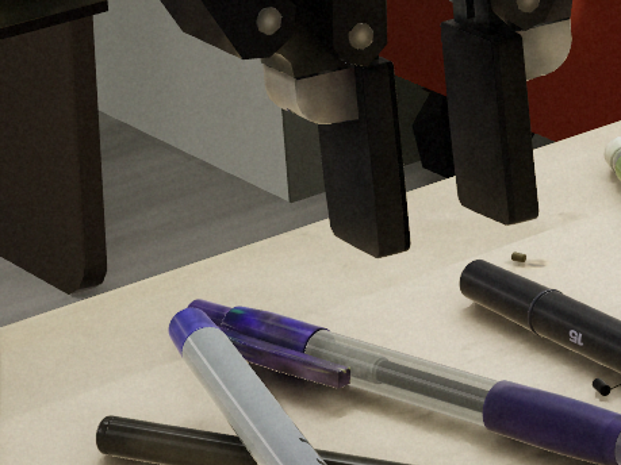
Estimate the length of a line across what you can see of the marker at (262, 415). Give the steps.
Actual size ≈ 1.1 cm
Endpoints: (236, 435), (279, 404)
Size in the image = sqrt((279 - 236)^2 + (435 - 404)^2) = 53 px
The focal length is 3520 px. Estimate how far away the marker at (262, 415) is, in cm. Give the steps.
Depth = focal length * actual size / size in the image = 3520 * 1.1 / 53 = 73.1 cm
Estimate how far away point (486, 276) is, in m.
0.794
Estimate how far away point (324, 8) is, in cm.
64.9
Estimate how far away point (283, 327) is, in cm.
77.2
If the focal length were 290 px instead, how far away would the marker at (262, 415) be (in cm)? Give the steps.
Depth = focal length * actual size / size in the image = 290 * 1.1 / 53 = 6.0 cm
